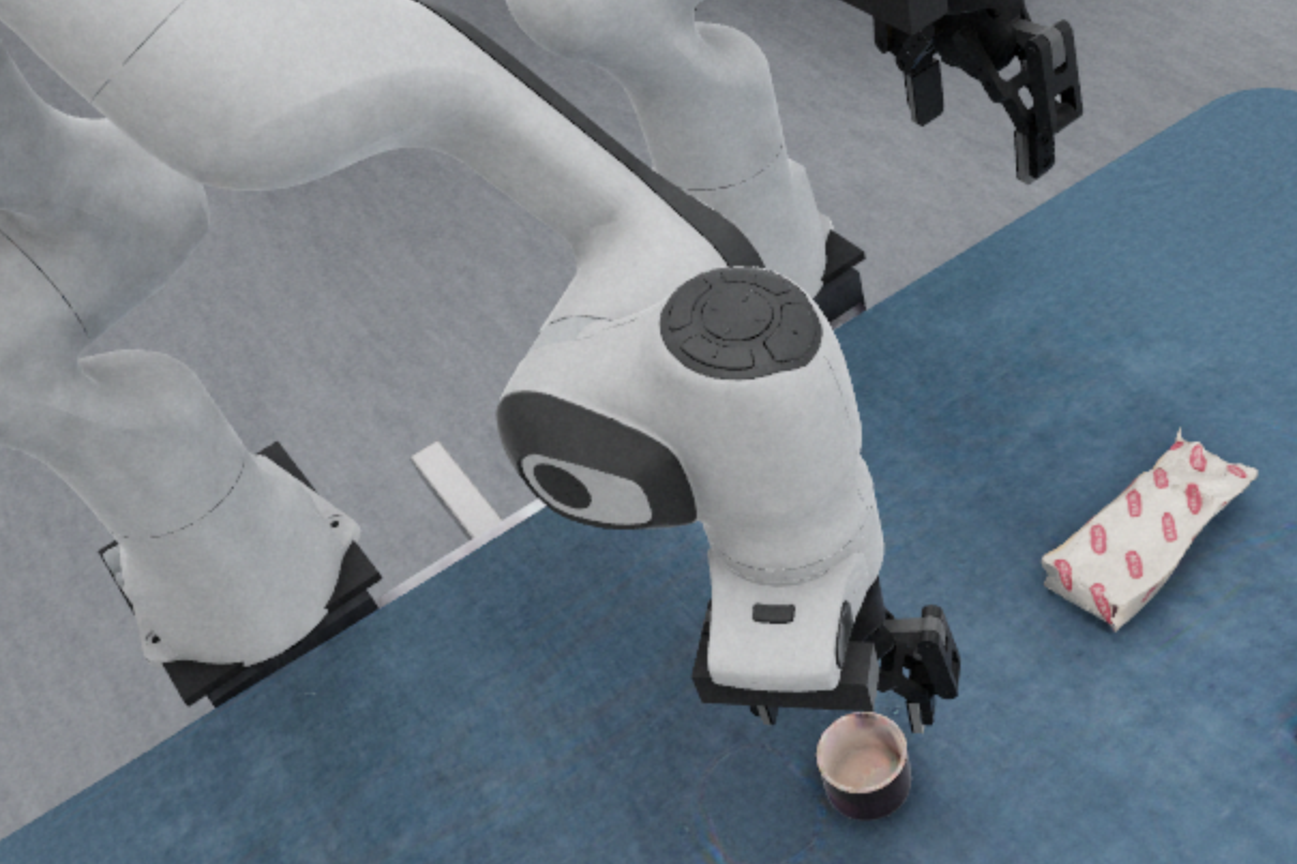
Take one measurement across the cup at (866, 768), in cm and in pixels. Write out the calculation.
Actual size ≈ 6.7 cm
Edges: (848, 714), (882, 816)
Size in the image = √((882 - 848)² + (816 - 714)²) = 108 px
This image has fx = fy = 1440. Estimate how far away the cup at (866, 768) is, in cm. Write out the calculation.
Depth = focal length × actual size / size in the image = 1440 × 6.7 / 108 = 89.3 cm
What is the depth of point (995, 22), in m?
0.777
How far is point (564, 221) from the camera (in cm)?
74.4
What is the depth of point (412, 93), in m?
0.641
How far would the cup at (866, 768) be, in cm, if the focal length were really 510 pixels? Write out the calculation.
Depth = focal length × actual size / size in the image = 510 × 6.7 / 108 = 31.6 cm
